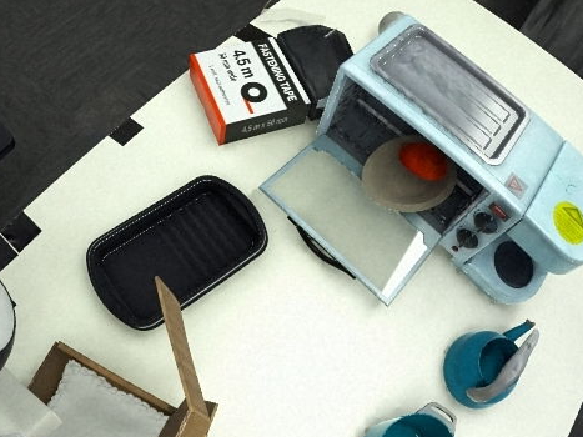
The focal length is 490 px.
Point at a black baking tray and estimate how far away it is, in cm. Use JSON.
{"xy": [169, 245], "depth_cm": 70.3}
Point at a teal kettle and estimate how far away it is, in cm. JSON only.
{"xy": [496, 370], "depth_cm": 65.3}
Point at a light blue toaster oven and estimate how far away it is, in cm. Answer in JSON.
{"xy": [504, 236], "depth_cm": 71.8}
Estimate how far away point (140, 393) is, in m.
0.498
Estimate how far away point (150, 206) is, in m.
0.703
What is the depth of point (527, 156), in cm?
59.9
